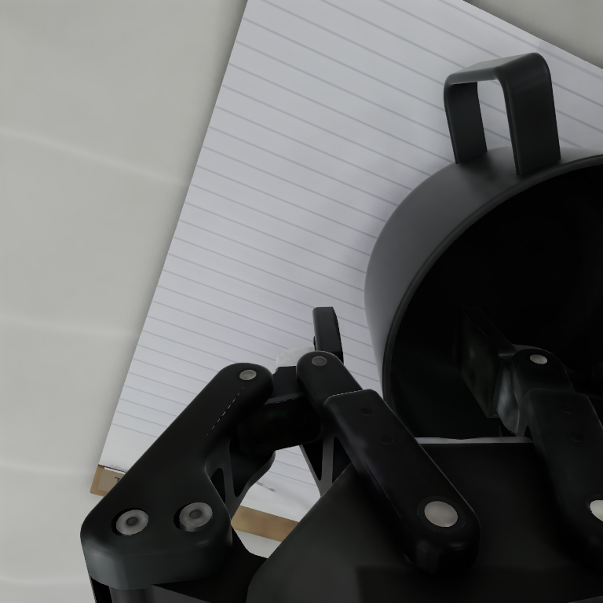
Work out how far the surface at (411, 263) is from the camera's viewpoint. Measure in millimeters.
The surface at (411, 263) sits about 143 millimeters away.
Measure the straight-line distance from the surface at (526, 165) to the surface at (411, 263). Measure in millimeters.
About 40 millimeters, straight-line.
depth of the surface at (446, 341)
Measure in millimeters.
It's roughly 238 millimeters from the lens.
